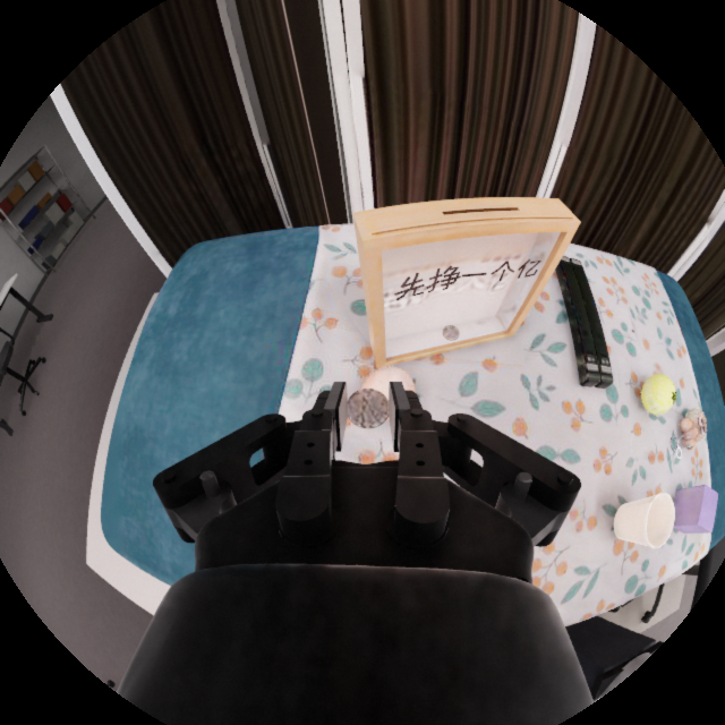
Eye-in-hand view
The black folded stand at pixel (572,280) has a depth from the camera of 40.2 cm.
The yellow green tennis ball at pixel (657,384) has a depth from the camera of 27.4 cm.
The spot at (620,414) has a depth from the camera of 31.7 cm.
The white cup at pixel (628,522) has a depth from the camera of 21.6 cm.
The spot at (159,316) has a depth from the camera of 48.7 cm.
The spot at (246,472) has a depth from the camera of 9.0 cm.
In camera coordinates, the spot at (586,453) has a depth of 30.3 cm.
